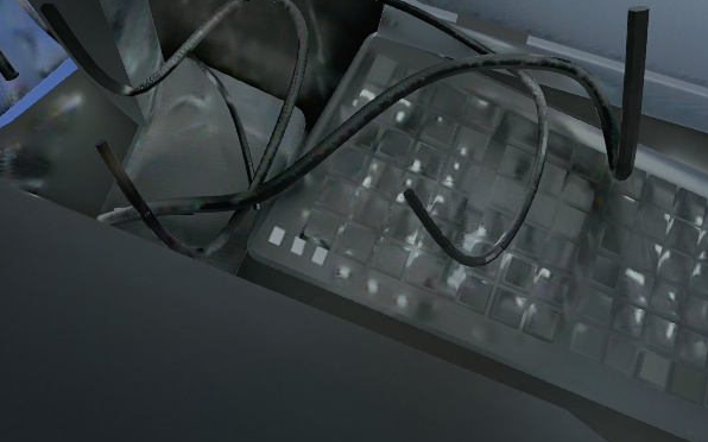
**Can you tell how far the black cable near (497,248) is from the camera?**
I'd say 324 mm.

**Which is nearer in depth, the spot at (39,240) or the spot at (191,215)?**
It's the spot at (39,240).

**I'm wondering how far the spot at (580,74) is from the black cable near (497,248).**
Just about 99 mm.

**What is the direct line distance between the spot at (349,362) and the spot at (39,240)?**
Roughly 97 mm in a straight line.

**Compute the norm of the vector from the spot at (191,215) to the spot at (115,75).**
About 84 mm, straight-line.

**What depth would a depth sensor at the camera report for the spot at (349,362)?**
Looks like 200 mm.

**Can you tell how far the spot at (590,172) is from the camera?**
Estimated at 361 mm.

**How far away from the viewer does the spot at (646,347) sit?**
It's 345 mm away.

